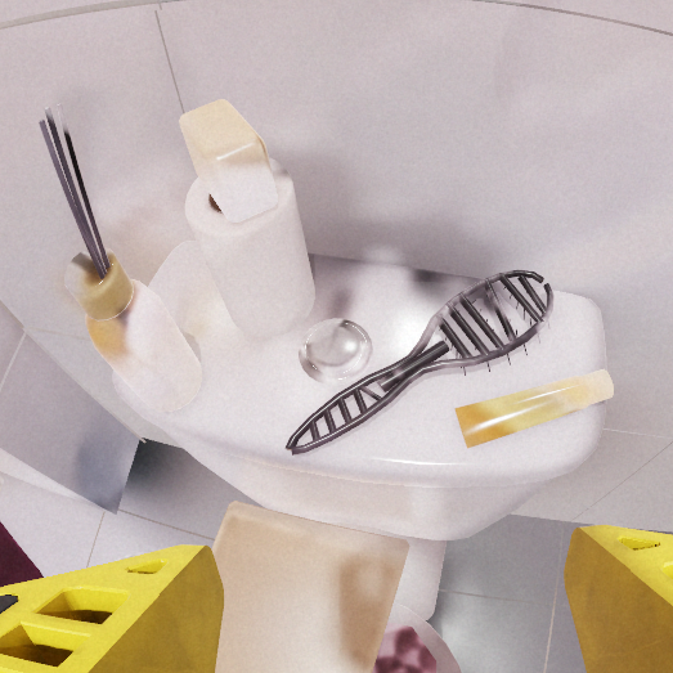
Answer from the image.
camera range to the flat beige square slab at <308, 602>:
23.1in
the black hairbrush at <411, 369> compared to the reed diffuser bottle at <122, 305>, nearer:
the reed diffuser bottle
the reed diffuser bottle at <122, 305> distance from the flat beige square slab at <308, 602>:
17.7in
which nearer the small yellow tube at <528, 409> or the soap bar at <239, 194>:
the soap bar
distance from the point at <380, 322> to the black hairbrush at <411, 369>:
2.2in
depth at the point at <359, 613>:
22.6in
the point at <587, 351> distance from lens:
14.3in
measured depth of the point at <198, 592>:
3.2in
